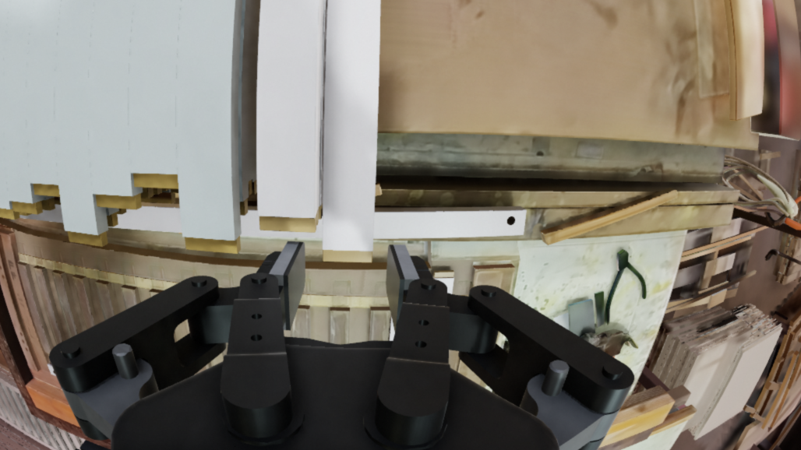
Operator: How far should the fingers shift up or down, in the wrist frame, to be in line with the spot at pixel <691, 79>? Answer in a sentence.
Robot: Move 10.4 centimetres up.
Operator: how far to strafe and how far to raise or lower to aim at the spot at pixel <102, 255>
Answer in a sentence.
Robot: I'd say 33.1 centimetres left and 10.8 centimetres down.
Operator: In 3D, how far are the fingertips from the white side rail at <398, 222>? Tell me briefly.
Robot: 14.9 centimetres.
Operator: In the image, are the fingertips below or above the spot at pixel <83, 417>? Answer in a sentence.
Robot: In the image, the fingertips are above the spot at pixel <83, 417>.
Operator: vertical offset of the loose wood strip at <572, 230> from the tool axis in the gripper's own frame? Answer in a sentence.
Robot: Move 4.0 centimetres down.
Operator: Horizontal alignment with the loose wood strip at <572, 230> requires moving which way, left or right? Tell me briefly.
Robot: Right for the loose wood strip at <572, 230>.
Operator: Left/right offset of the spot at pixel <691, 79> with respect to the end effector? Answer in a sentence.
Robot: That's 26.2 centimetres right.
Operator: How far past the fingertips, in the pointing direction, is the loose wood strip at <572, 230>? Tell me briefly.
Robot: Close to 15.7 centimetres.
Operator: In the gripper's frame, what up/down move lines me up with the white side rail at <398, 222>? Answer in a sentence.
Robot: You'd move 2.2 centimetres down.
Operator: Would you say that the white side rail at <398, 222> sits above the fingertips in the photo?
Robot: Yes.
